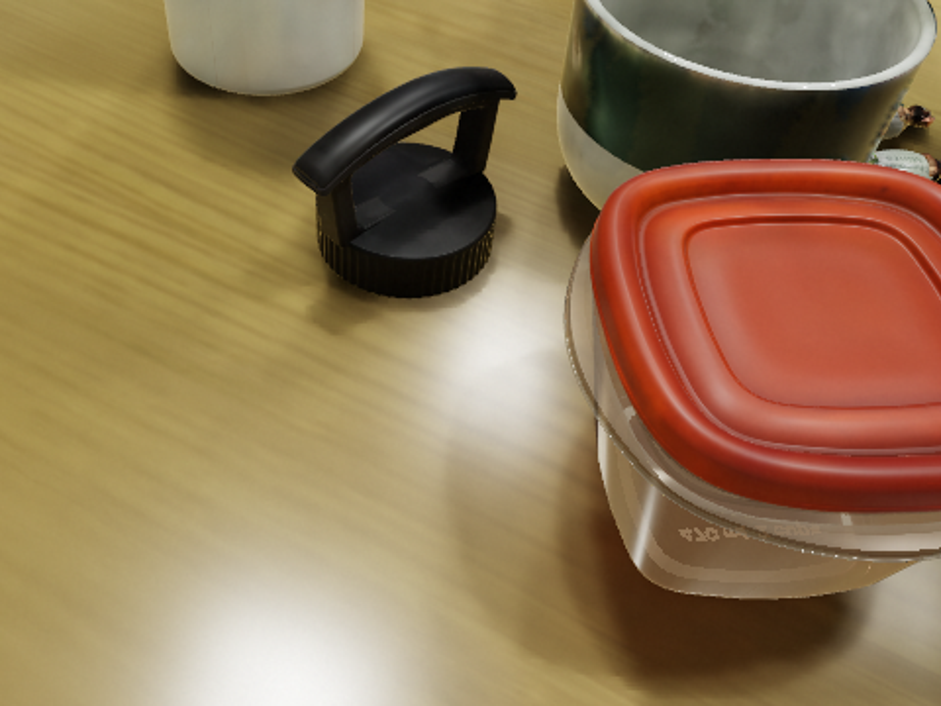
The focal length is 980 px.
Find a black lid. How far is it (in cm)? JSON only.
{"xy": [371, 226], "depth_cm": 35.1}
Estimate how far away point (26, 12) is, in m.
0.482
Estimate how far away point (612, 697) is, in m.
0.263
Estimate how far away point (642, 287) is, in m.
0.250
